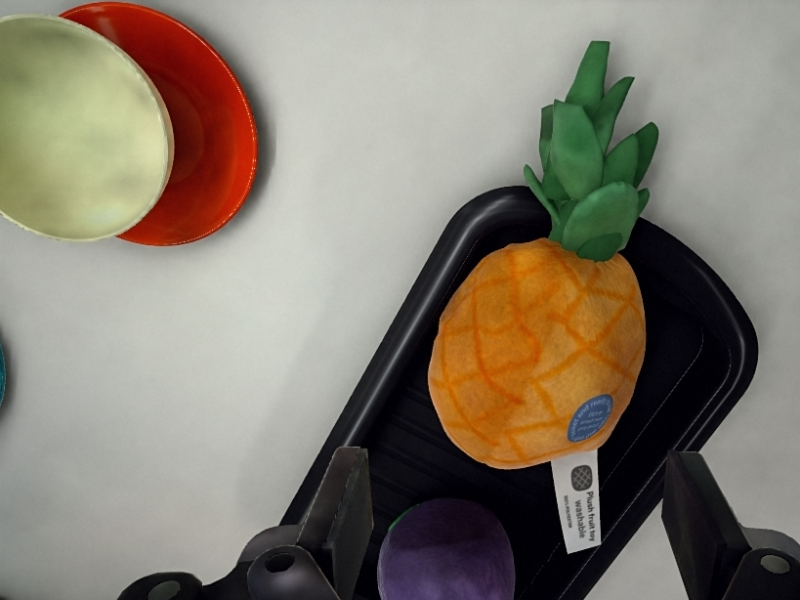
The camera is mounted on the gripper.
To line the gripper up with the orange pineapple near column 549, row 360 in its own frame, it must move 0.8 centimetres up.
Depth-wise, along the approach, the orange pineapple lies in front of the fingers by 5.2 centimetres.
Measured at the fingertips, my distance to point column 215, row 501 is 23.5 centimetres.
